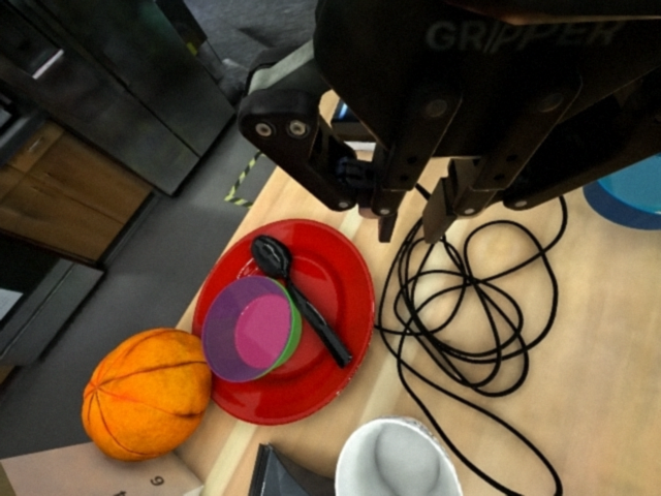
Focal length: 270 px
<question>Depth estimate for the black spoon at <262, 250>, please. Give it in centimetres. Just the number.</question>
<answer>38.5</answer>
<question>Find the distance between the pink bowl at <244, 338> and the camera. Give it in centimetres. Just the number.</question>
<answer>35.5</answer>
<question>I'd like to know which is nearer the camera: pixel <284, 98> or the black cable at <431, 337>.</question>
<answer>pixel <284, 98></answer>
<question>Distance of the orange ball at <149, 391> from the lens? Give it in centimetres. Just the number.</question>
<answer>27.3</answer>
<question>does the camera sit more than 5 cm from pixel <403, 121></question>
<answer>yes</answer>
<question>Estimate the camera's range to pixel <318, 413>. Give it in centimetres. Just the number.</question>
<answer>30.2</answer>
<question>What's the straight distance from the black spoon at <262, 250> over to the orange ball at <149, 391>? Give it in centimetres. Just the number.</question>
<answer>20.0</answer>
